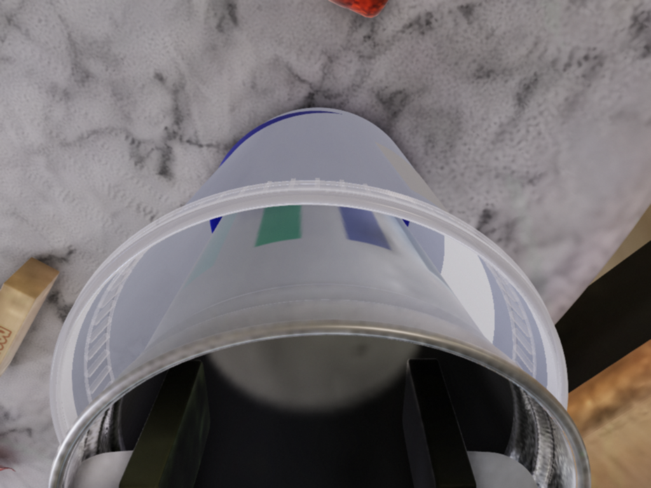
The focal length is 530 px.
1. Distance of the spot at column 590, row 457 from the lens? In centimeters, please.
24.8 cm
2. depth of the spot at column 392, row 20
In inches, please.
8.2 in
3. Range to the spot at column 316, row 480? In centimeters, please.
15.5 cm
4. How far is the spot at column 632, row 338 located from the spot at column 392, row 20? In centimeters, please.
21.5 cm
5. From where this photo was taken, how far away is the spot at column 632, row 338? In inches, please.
11.3 in
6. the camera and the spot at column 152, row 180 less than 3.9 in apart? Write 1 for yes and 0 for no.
0
